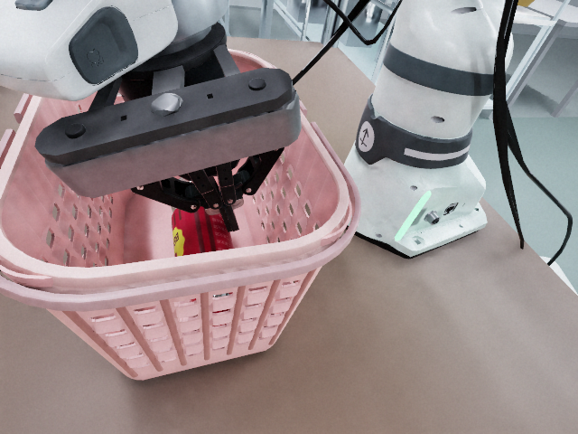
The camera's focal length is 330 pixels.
- I'm trying to tell which is farther from the camera, pixel (159, 392) or pixel (169, 250).
- pixel (169, 250)
- Please compare pixel (341, 372) and pixel (362, 214) and say which is nearer to the camera.
- pixel (341, 372)
- In this image, is pixel (383, 92) over 20 in away from the camera? Write 1 for yes and 0 for no.
- 0
- What depth would a depth sensor at the camera report for pixel (13, 293)?
- 5.3 in
- Quick one: depth of pixel (423, 44)?
- 11.3 in
- how far pixel (341, 372) from pixel (159, 392)
- 6.1 in
